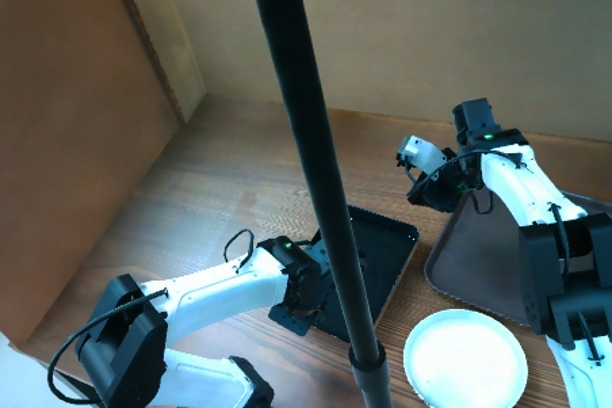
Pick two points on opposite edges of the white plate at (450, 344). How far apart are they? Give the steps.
Real size ≈ 18.4 cm
Edges: (403, 358), (525, 358)
Size in the image = 525 - 403 = 122 px
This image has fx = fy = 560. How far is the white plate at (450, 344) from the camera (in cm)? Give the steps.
Distance from the camera = focal length · real size / size in the image = 560 · 18.4 / 122 = 84.5 cm
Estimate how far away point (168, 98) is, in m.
1.466
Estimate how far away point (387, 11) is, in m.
1.145
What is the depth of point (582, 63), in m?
1.046
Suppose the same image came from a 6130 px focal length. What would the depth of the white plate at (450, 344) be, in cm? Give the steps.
Distance from the camera = focal length · real size / size in the image = 6130 · 18.4 / 122 = 924.5 cm
